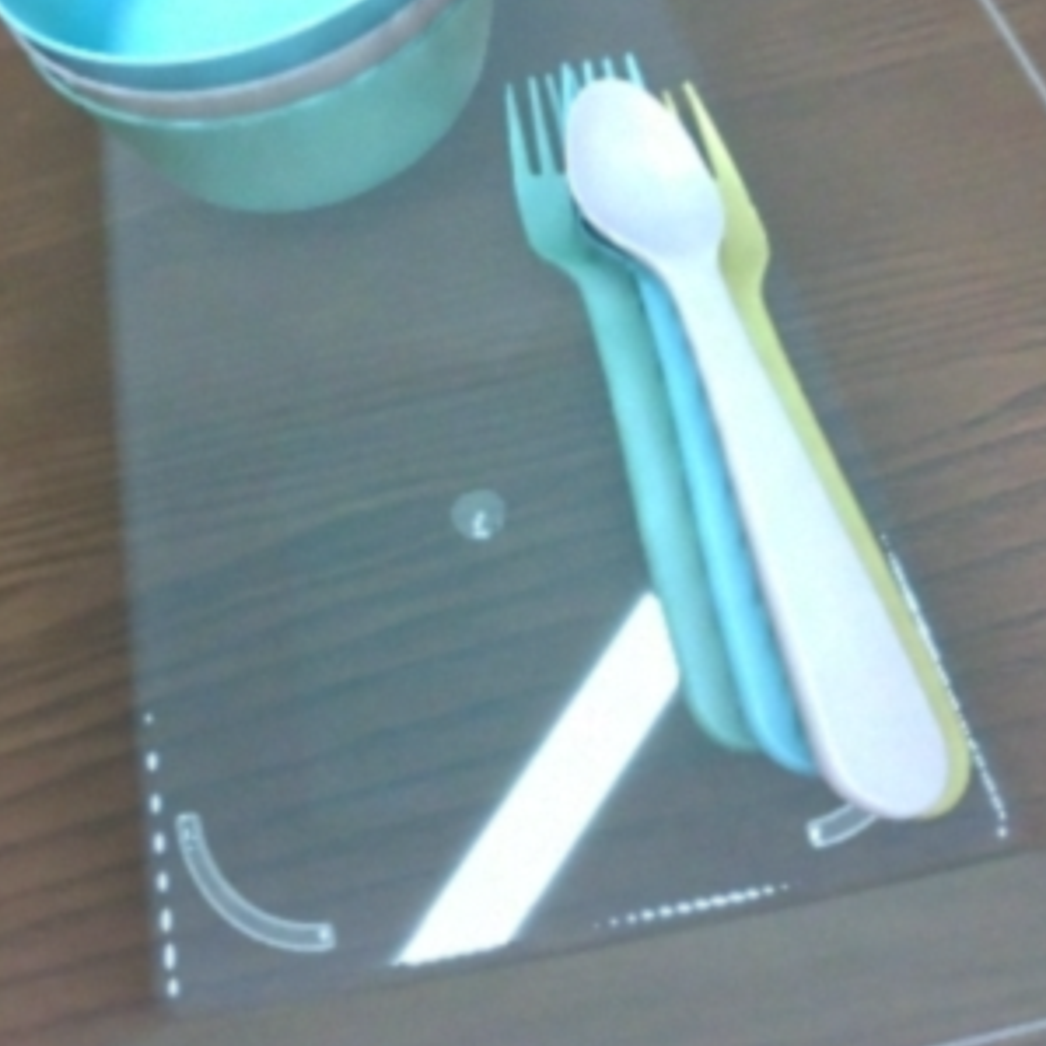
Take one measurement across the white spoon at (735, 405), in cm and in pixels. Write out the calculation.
True size ≈ 15.9 cm
Edges: (596, 80), (913, 818)
Size in pixels = √((913 − 596)² + (818 − 80)²) = 803 px
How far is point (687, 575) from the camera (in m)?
0.172
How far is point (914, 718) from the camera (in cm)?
14.3
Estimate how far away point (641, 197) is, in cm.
20.0
